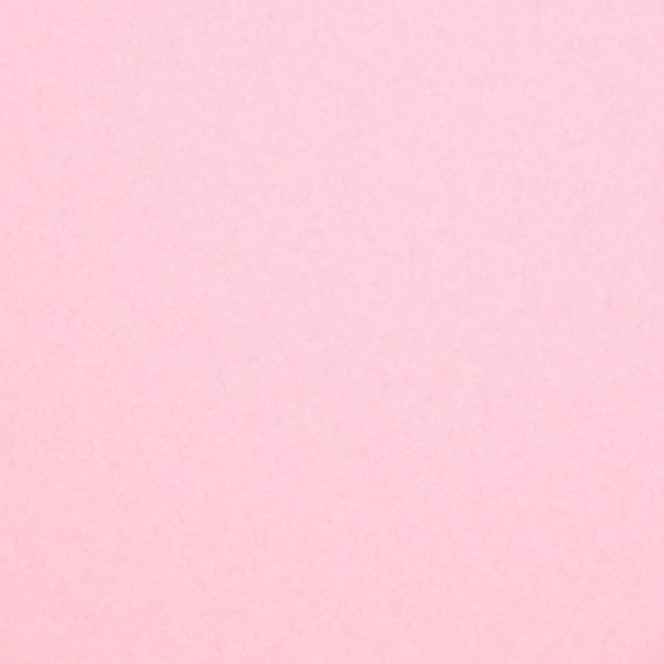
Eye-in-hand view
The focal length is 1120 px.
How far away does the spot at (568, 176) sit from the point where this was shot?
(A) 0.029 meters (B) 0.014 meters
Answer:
(A)
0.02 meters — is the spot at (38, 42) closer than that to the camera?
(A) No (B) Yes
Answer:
(A)
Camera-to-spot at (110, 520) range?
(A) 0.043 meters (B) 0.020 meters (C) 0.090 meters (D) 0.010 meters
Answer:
(B)
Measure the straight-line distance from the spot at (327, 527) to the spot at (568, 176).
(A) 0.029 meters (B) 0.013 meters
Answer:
(B)
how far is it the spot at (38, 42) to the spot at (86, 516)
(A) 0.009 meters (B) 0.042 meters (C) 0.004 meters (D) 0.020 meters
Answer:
(D)
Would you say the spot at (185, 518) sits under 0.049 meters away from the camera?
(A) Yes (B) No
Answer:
(A)
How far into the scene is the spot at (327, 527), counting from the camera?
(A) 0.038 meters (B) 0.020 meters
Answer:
(B)
